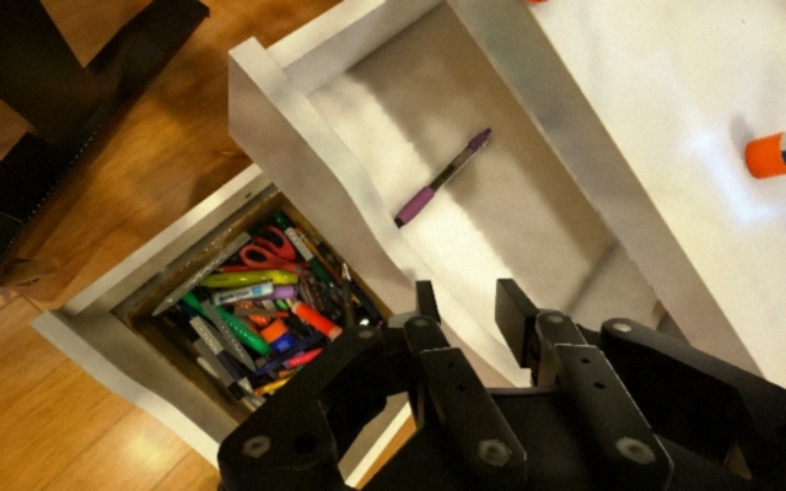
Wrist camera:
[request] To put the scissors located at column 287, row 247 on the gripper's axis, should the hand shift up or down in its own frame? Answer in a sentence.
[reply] For pointing at the scissors located at column 287, row 247, the required vertical shift in the tool frame is down.
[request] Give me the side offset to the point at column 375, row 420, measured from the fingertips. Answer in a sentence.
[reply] Relative to the jaws, the side-to-side position of the point at column 375, row 420 is 5.4 centimetres left.
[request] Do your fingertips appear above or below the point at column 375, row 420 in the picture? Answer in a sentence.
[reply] In the picture, the fingertips are above the point at column 375, row 420.
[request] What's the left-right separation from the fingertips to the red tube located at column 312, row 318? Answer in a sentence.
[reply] For the fingers to line up with the red tube located at column 312, row 318, the hand should shift 12.8 centimetres left.
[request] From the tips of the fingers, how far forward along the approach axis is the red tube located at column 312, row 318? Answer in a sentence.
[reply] Moving straight along its axis, the tool tip reaches the level of the red tube located at column 312, row 318 after 24.3 centimetres.
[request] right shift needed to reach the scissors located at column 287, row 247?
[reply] No
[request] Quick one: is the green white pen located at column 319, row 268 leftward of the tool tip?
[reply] Yes
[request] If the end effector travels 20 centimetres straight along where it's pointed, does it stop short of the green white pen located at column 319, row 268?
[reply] Yes
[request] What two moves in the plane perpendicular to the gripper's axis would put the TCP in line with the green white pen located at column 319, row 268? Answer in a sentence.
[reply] To line the gripper up with the green white pen located at column 319, row 268 in its own frame, it should move 12.1 centimetres left and 8.5 centimetres down.
